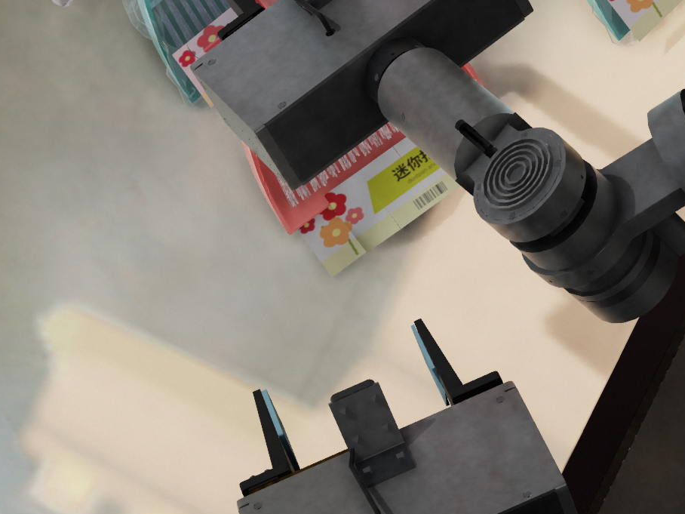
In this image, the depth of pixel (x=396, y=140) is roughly 145 cm.
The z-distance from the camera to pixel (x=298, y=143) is 125 cm.
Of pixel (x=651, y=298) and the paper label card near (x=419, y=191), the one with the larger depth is the paper label card near (x=419, y=191).
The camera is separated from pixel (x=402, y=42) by 125 cm.
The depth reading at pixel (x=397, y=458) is 127 cm.
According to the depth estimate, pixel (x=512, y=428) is 126 cm from the camera.
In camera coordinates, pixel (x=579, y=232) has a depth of 115 cm.
